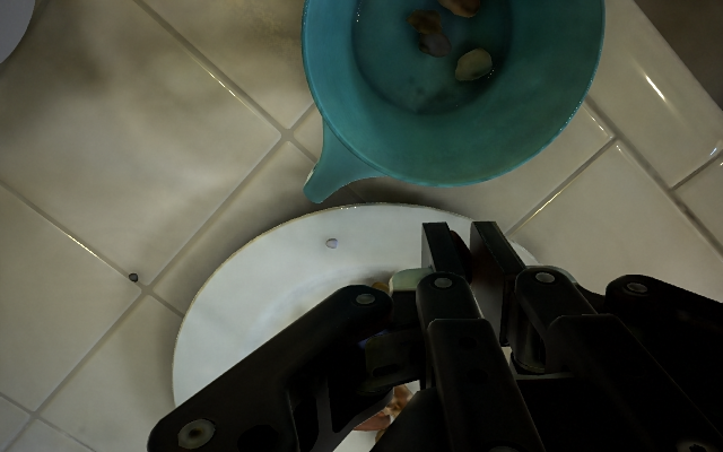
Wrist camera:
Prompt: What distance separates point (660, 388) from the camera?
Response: About 8.3 centimeters.

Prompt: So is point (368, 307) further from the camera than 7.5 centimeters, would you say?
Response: Yes.

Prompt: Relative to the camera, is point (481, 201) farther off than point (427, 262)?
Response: Yes.

